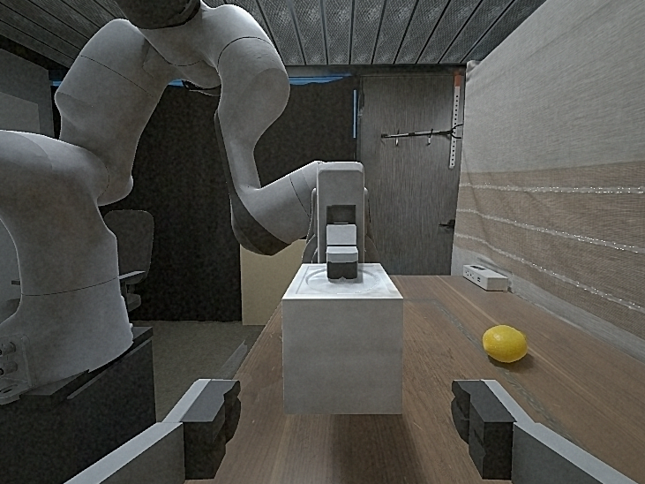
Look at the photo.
horizontal and vertical gripper correction for the surface at 294,354: 2.2 cm left; 0.6 cm up
the surface at 232,49 alignment move from the gripper's centerline: 16.4 cm left; 30.6 cm up
measured fingertip distance to the small white block near 349,368: 1.3 cm
the surface at 232,49 along-axis offset from the jaw tips: 25.6 cm
Euclidean distance to the surface at 331,362 from fingertips: 1.4 cm
the surface at 294,354 forward separation from fingertips along the gripper's pointing direction: 1.3 cm
